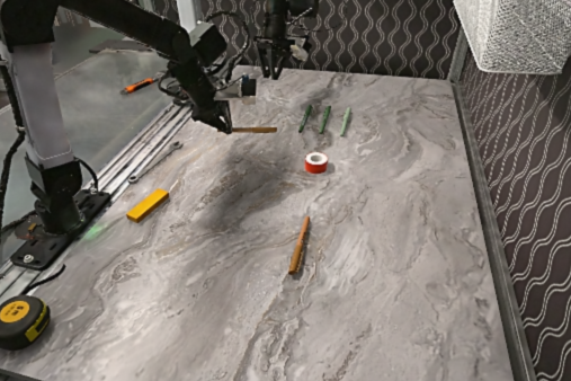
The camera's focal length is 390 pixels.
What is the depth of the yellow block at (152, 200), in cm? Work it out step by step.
Actual span ≈ 9.0 cm
Edge pixels: (130, 219), (165, 191)
Span in pixels = √((165 − 130)² + (219 − 191)²) = 45 px
Distance = focal length × actual span / span in pixels = 390 × 9.0 / 45 = 78.0 cm
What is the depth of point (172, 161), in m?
0.90
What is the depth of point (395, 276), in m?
0.62
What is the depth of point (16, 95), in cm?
58.0
